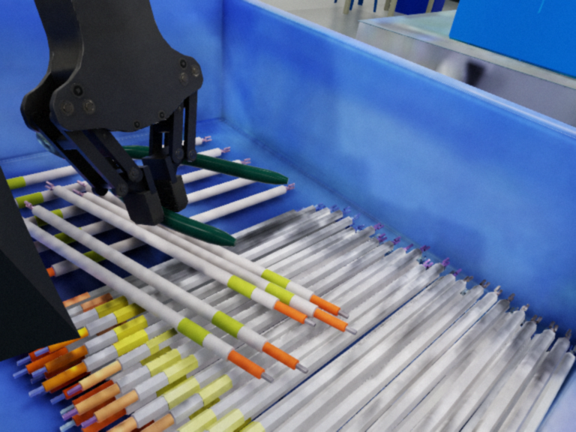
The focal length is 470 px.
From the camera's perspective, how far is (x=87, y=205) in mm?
322

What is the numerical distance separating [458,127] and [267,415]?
0.716ft

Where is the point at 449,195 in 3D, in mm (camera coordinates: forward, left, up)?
(333, -116, 15)

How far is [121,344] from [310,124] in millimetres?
255

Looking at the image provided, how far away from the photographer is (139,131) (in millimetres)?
452

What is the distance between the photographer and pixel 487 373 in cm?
25.4

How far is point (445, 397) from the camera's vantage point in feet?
0.780

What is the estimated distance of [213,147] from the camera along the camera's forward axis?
0.457 m

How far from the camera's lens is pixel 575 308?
0.956 feet

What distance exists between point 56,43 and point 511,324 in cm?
29.2

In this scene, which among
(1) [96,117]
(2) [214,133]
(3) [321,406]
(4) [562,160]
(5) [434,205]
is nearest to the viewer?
(1) [96,117]

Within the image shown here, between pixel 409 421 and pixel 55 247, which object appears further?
pixel 55 247

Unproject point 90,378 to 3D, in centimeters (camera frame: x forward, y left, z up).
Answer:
(21.7, 9.2, -7.6)

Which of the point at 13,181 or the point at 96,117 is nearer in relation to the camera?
the point at 96,117

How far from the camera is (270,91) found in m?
0.441

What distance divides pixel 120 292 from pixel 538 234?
255mm

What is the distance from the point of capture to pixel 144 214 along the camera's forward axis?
23.7 centimetres

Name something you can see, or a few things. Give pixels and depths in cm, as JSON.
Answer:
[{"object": "cutting pliers", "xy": [208, 160], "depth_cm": 30.0}]
